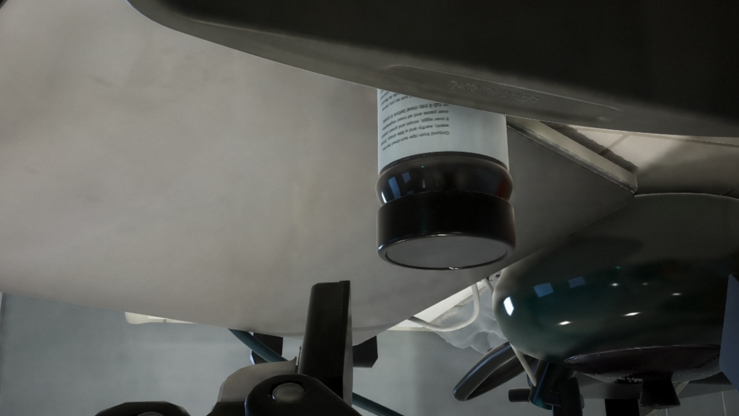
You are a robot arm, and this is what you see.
Question: Is it the point at column 497, row 214 or the white cord near column 476, row 311 that's farther from the camera? Answer in a sentence.
Answer: The white cord near column 476, row 311 is more distant.

Question: how far is it the point at column 646, row 169 to the white cord near column 476, row 311
In centimeters, please. Tell me briefly.
Answer: Somewhere around 15.3 cm.

Question: How far from the camera would you say the point at column 251, row 230 is? In centimeters, please. Tell me briefly.
Answer: Roughly 43.8 cm.

Question: distance from the point at column 251, row 230 to the point at column 497, row 214? In centimeters, please. Tell me briefly.
Answer: Around 20.7 cm, point to point.

Question: I need to know if the point at column 250, row 334 is closer than 30 cm to the camera. Write 1 for yes and 0 for no.
Answer: 0

